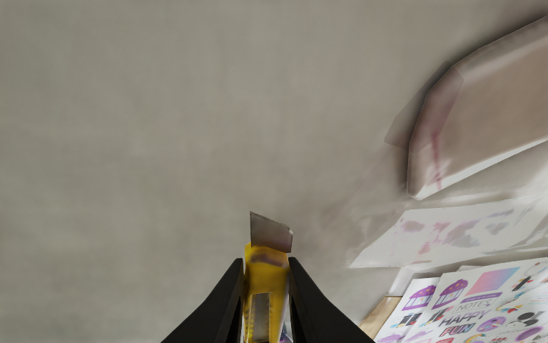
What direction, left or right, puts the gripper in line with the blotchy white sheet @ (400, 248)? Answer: Right.
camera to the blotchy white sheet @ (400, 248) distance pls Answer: Around 177 mm.
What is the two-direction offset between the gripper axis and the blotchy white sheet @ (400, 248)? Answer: Right by 101 mm / down by 41 mm.
